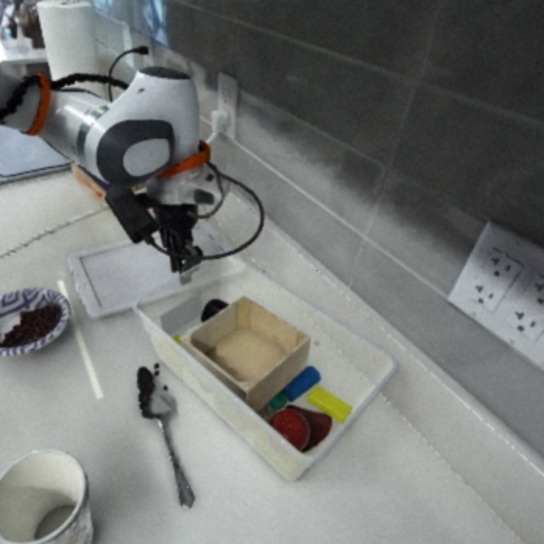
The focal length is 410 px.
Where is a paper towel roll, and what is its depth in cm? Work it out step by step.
Position in the image: (72, 45)
Opposite edges: (43, 41), (94, 34)
Size in the image = sqrt((94 - 43)**2 + (41 - 34)**2) = 51 px
Real size ~ 17.4 cm
Depth = focal length * real size / size in the image = 410 * 17.4 / 51 = 139.9 cm
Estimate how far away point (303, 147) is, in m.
0.652
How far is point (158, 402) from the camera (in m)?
0.590
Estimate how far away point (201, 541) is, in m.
0.469
